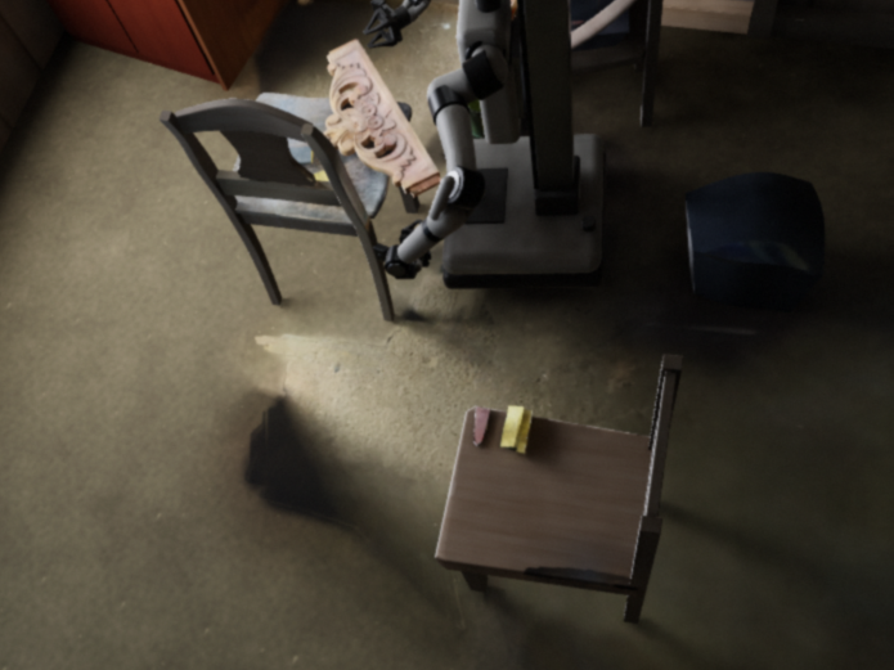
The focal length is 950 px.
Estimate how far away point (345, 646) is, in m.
2.701
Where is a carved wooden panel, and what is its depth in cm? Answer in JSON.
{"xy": [410, 165], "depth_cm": 265.2}
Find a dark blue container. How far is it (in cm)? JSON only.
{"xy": [740, 241], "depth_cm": 257.2}
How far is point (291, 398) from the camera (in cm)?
302.0
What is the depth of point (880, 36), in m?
3.045
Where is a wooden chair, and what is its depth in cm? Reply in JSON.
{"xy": [493, 511], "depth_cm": 228.7}
